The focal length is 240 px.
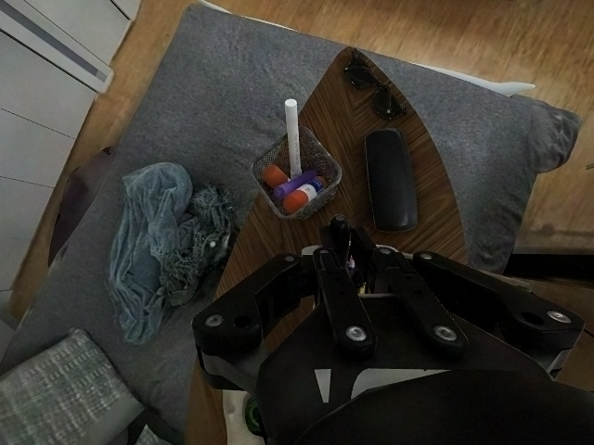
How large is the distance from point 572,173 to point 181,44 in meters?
1.89

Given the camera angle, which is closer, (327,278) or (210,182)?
(327,278)

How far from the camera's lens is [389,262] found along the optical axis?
11.5 centimetres

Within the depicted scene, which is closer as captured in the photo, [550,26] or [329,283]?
[329,283]

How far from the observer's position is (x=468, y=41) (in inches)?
50.28

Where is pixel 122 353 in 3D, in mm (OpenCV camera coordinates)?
(-672, 507, 935)

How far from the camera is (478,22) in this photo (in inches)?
50.31

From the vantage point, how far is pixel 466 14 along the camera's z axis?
1.29 metres

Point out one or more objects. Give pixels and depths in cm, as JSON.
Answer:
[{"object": "black glasses case", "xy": [398, 208], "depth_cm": 34.3}, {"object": "container", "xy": [275, 208], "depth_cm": 30.8}, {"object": "white paint marker", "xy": [292, 147], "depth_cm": 32.3}, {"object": "sunglasses", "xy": [355, 74], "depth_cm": 41.8}]

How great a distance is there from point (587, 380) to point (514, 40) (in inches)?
63.84

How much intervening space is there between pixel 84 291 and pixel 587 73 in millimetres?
2489

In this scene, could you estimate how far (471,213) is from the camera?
2.539 ft

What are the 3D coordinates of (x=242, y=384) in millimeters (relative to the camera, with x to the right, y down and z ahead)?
(-17, 51, 77)

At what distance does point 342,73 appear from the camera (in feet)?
1.40

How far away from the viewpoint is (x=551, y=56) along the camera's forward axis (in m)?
1.20

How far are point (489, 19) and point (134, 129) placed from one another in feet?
6.07

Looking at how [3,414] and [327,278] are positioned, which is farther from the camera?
[3,414]

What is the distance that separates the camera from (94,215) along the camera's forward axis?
3.490ft
